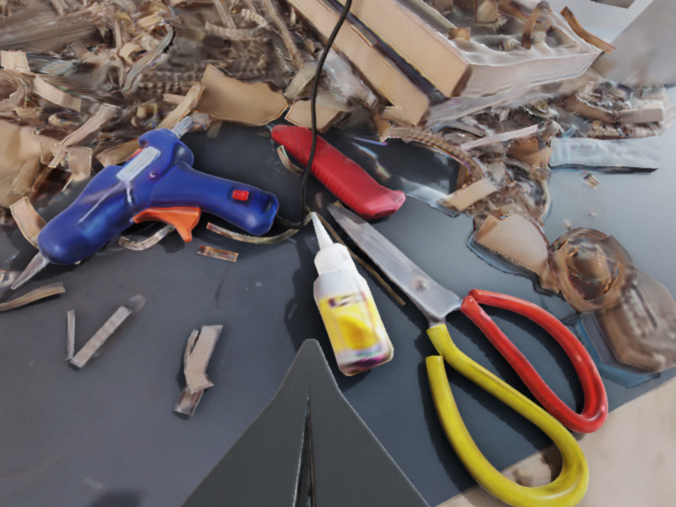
Question: How far does the camera sit from the blue hot glue gun @ (175, 189) (centimeters)? Leave out the unit.
Answer: 17.5

Question: How far does the camera sit from the surface at (558, 154) (centimeters)? Leave out the unit.
Answer: 33.7

Question: How far does the camera sit from the surface at (662, 183) (centimeters)? Leave out the unit.
Answer: 38.5

Question: How far does the camera sit from the surface at (269, 53) (centimeters)? Leave out the unit.
Answer: 29.5

Question: How far does the camera sit from the surface at (477, 452) (centimeters)? Leave out the unit.
Answer: 16.6

Question: How far does the camera sit from the surface at (191, 415) (centimeters)? Leave out the unit.
Answer: 14.4

Question: Is the surface at (605, 91) farther from the camera than the surface at (597, 464), or is it the other way around?
Answer: surface at (605, 91)

Question: Judging from the image, how far is the surface at (477, 452) from the blue hot glue gun @ (175, 189) (centimeters)? Leave out the unit.
Answer: 23.1

